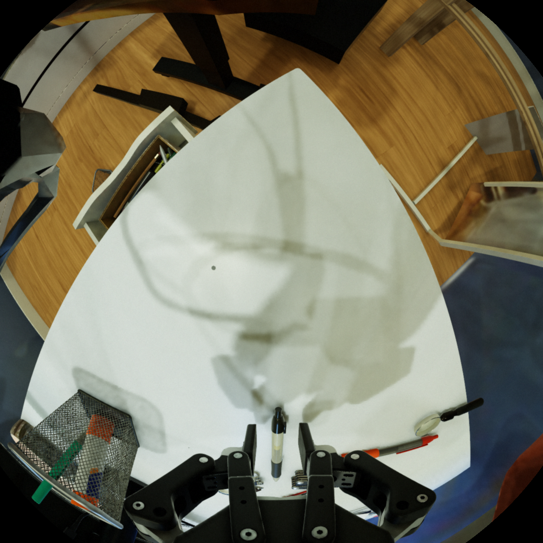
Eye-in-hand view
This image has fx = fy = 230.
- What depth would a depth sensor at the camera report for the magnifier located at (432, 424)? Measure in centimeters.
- around 15.5 cm
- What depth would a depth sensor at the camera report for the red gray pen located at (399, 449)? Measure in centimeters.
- around 16.4 cm
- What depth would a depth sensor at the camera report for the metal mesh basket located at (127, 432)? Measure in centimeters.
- around 14.8 cm
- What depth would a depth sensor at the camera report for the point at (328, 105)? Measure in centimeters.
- around 9.6 cm
